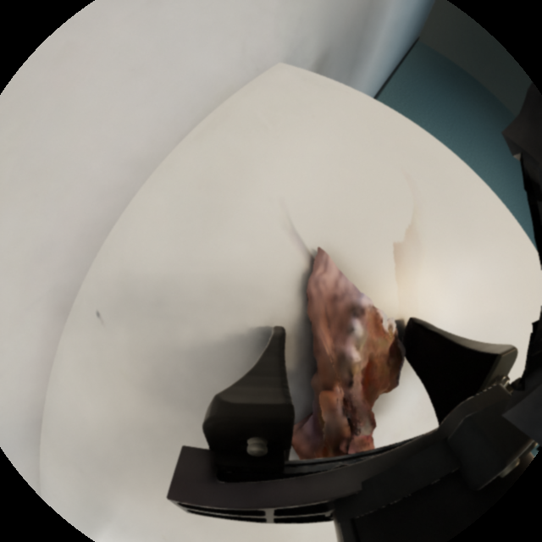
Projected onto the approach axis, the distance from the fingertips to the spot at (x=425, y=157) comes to 6 centimeters.
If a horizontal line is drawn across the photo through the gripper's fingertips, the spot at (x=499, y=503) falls below it.
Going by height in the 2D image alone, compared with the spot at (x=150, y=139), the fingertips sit lower.
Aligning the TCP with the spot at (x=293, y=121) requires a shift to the left.
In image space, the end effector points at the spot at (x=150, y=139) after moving up.
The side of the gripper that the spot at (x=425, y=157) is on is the right.
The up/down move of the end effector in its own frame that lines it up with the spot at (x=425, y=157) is 12 centimeters up.
